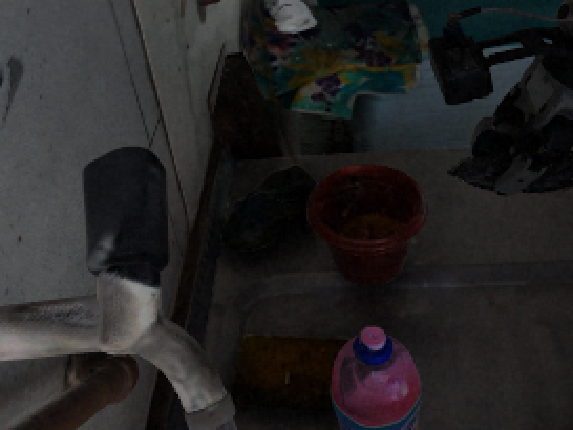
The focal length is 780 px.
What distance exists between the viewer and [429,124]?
135.1 cm

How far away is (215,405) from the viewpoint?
24.2cm

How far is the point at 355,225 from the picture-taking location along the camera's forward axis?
0.90m

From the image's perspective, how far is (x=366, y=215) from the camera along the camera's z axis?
0.90 meters

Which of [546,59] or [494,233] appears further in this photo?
[494,233]

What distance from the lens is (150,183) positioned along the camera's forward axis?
0.25 meters

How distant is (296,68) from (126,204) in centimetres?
99.9

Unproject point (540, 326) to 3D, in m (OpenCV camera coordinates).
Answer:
(0.261, 0.113, 0.811)

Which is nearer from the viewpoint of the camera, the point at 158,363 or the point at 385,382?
the point at 158,363

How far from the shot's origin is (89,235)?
251 mm

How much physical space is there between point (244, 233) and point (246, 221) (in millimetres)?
16

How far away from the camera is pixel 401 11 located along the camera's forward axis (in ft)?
4.29

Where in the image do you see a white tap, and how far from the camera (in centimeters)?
(112, 321), 23.9 centimeters

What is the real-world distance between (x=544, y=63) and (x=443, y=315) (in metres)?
0.31

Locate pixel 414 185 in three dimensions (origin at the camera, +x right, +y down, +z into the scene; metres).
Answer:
(0.139, -0.032, 0.839)

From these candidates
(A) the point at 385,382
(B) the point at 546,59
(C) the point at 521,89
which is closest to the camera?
(A) the point at 385,382

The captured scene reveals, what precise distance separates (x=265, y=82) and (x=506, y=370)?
0.65 m

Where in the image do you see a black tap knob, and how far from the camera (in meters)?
[137,227], 0.246 meters

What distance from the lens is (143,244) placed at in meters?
0.24
